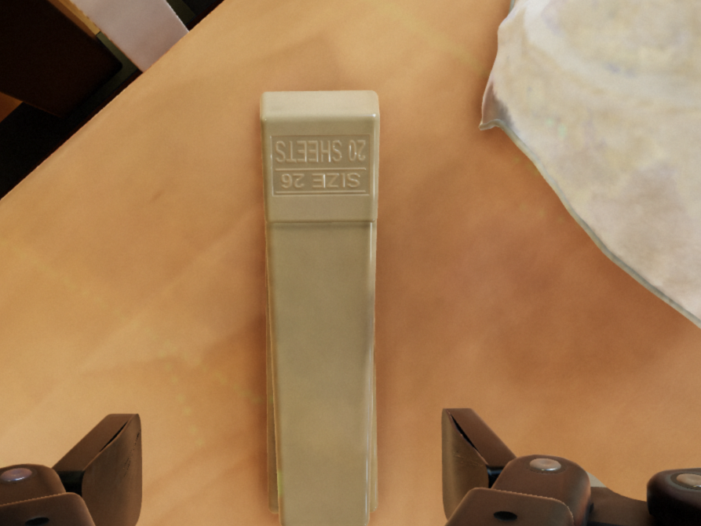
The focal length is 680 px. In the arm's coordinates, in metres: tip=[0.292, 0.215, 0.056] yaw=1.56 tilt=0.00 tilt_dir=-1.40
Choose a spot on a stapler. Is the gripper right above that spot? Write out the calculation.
Stapler: pixel (329, 348)
Where the gripper would land: (295, 401)
Gap right in the image ≈ 0.010 m
Gap up in the image ≈ 0.015 m
Image right, in the arm's axes = (cos(yaw), sin(yaw)) = (cos(1.56), sin(1.56)) = (0.011, 1.000)
Image up, in the arm's axes = (-sin(yaw), cos(yaw)) = (-1.000, 0.011)
Move = gap right * image right + gap up * image up = 0.010 * (0.011, 1.000) + 0.015 * (-1.000, 0.011) = (-0.015, 0.010) m
New position = tip + move = (0.292, 0.215) + (-0.015, 0.010) = (0.277, 0.225) m
Distance to move = sqrt((-0.015)^2 + 0.010^2) = 0.018 m
Lined up (within 0.02 m)? 0.018 < 0.02, so yes
